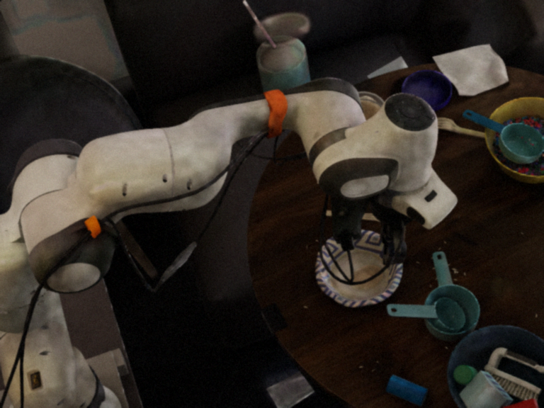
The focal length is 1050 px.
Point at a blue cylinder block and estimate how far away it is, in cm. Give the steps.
Position in the image: (394, 386)
Endpoints: (388, 382), (425, 398)
Apparent size = sqrt((425 - 388)^2 + (398 - 382)^2) = 40 px
Real size ≈ 6.3 cm
Distance = focal length * real size / apparent size = 1050 * 6.3 / 40 = 165.4 cm
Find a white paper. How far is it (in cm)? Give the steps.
Position in the image: (485, 69)
Endpoints: (447, 77), (504, 63)
Apparent size = sqrt((504 - 447)^2 + (77 - 63)^2) = 59 px
Real size ≈ 11.8 cm
Distance = focal length * real size / apparent size = 1050 * 11.8 / 59 = 210.0 cm
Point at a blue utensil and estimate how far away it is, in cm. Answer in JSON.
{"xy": [513, 151], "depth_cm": 187.0}
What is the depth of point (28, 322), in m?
1.34
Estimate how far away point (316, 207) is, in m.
1.89
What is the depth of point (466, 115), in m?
1.88
